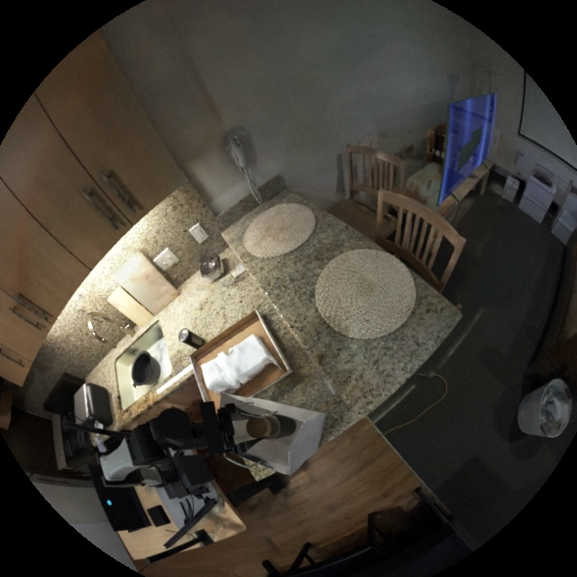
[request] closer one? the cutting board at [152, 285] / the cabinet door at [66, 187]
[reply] cabinet door
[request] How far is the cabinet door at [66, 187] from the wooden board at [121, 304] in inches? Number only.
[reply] 33.3
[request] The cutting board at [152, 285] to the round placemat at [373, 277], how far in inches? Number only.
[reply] 46.0
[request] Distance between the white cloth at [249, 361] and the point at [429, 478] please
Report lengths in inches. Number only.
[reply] 59.5
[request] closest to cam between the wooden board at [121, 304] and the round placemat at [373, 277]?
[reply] round placemat
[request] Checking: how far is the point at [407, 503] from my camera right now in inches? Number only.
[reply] 33.1
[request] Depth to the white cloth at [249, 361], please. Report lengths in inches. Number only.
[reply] 33.3
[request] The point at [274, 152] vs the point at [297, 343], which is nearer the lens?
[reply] point at [297, 343]
